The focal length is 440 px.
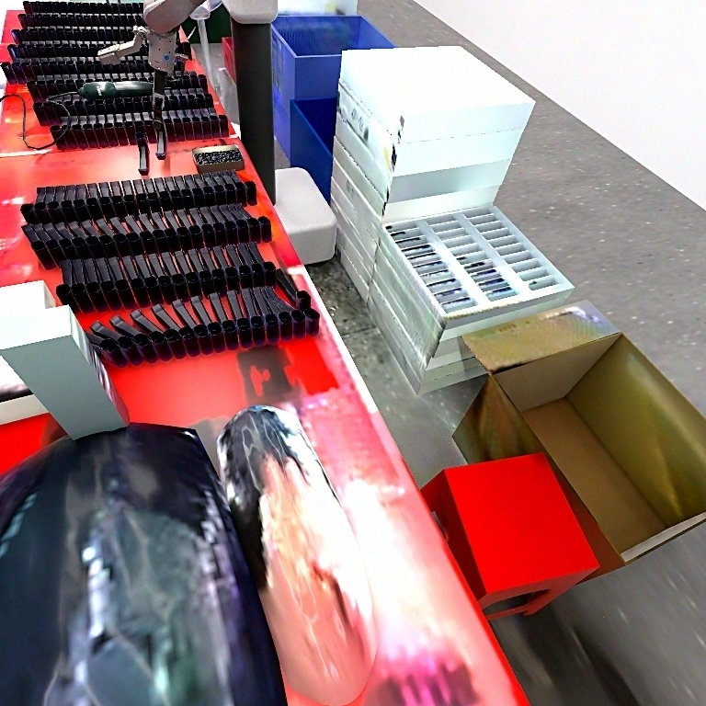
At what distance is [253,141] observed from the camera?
1688mm

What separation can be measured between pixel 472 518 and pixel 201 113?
1.391m

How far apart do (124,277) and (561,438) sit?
1562mm

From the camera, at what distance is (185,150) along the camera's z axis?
127.2cm

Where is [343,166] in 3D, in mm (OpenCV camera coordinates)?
(-41, -782, 1861)

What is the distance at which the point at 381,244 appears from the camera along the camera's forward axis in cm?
170.6

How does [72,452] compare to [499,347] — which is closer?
[72,452]

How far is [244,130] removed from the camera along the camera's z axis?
1.673 metres

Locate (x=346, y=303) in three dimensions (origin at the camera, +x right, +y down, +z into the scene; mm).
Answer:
(-31, -223, 2011)

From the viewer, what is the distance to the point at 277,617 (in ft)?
1.911

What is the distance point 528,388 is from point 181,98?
1471 mm

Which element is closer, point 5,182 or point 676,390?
point 5,182

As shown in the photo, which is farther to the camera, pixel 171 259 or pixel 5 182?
pixel 5 182

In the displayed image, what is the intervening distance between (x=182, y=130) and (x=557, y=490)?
1.398 metres

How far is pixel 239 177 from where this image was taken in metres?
1.219

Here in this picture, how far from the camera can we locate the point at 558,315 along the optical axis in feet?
5.001

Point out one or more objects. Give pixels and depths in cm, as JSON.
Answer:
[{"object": "white stacked tray", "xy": [458, 104], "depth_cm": 144.8}, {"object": "white compartment tray", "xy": [503, 243], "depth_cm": 170.2}, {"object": "red stool", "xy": [492, 510], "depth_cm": 101.8}]

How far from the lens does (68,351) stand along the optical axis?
54.9cm
